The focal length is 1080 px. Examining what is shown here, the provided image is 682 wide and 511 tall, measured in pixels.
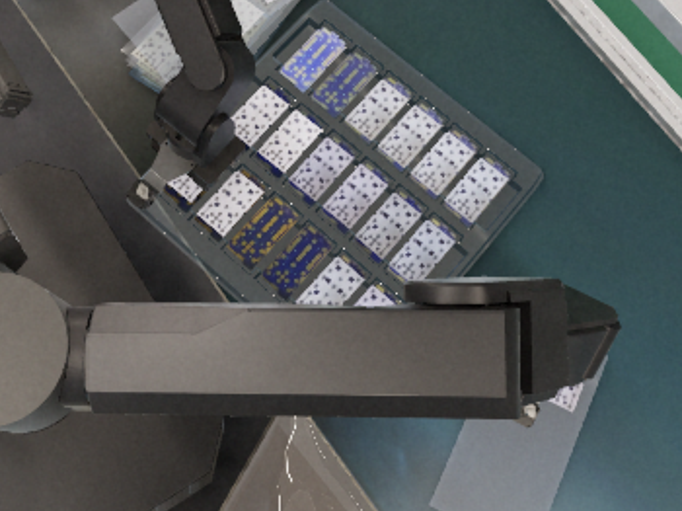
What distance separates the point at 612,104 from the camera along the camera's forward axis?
144.8 centimetres

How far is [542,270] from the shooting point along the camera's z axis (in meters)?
1.373

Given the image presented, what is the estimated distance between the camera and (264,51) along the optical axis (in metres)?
1.414

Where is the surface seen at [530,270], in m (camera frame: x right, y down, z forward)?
(0.235, 0.016, 1.372)

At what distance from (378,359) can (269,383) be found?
0.085 m

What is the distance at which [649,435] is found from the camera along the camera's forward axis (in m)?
1.331

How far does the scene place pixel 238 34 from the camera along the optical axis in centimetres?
114.8

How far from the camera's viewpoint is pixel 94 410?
85.6 cm

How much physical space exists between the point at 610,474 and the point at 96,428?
803mm

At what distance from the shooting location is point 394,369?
0.836 m

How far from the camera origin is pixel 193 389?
0.837m

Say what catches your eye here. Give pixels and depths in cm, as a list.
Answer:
- blue board (291, 258): 132.8 cm

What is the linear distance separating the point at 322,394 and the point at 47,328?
0.220 meters

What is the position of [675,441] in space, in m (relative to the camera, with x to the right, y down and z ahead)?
(0.392, 0.216, 1.333)
